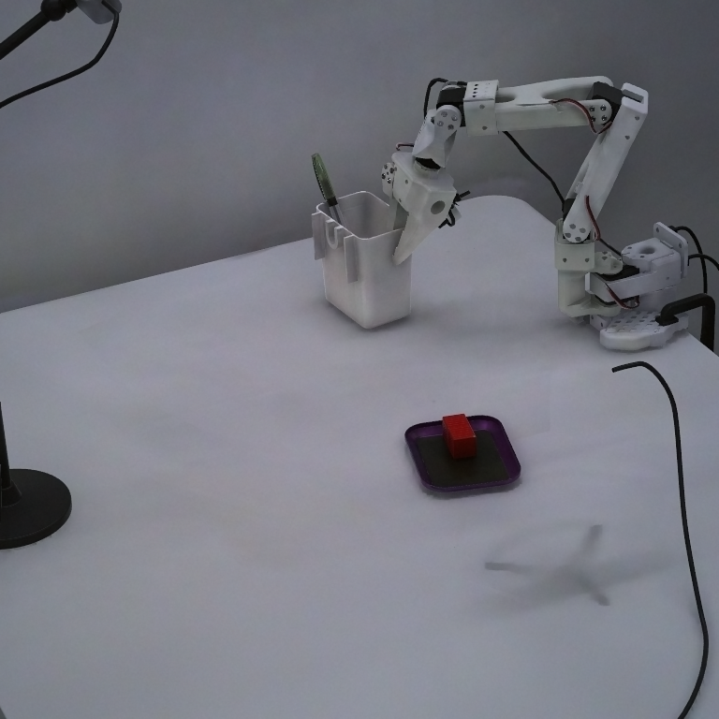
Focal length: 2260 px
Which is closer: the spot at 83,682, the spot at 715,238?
spot at 83,682

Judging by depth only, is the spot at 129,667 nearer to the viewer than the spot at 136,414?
Yes

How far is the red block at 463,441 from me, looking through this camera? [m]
1.94

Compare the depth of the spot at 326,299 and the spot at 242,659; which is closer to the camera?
spot at 242,659

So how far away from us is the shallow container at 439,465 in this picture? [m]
1.94

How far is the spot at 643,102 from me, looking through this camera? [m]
2.01

